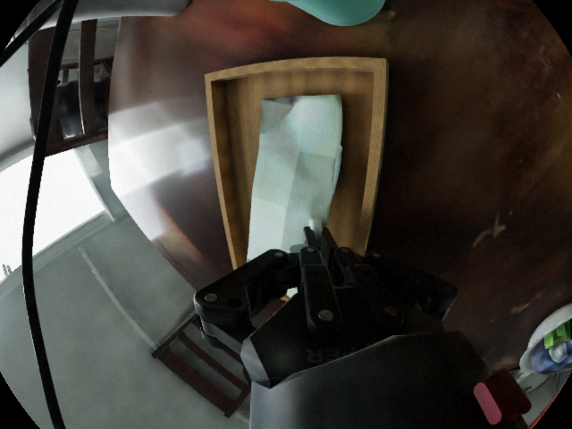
Along the camera's viewing axis, the wooden tray at (314, 63) is 13.1 cm out.
Along the camera's viewing axis, the white napkin at (301, 122) is 16.1 cm out.
Along the camera's viewing axis, the chair at (164, 349) is 70.9 cm out.
